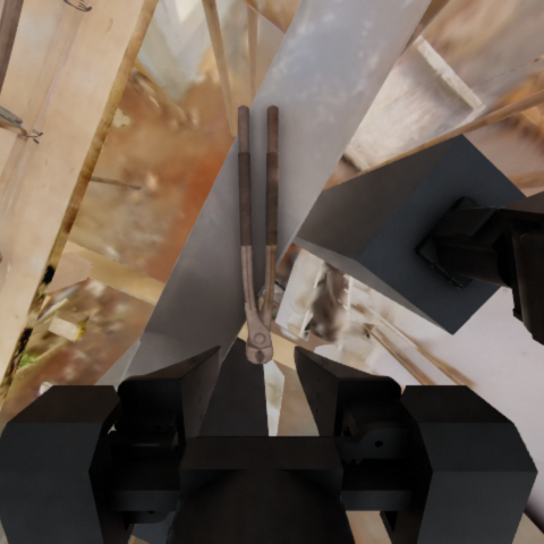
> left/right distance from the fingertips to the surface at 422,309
Around 6.8 inches to the right.
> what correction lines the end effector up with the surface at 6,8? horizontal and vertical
About 9.5 inches to the left and 11.7 inches up.
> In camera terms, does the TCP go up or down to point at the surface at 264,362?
It has to go down to point at the surface at 264,362.
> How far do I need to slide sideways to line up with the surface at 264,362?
Just about 0.3 inches to the right.
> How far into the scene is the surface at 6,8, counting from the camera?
8.6 inches or so.
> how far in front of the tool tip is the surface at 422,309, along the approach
2.6 inches in the pointing direction.
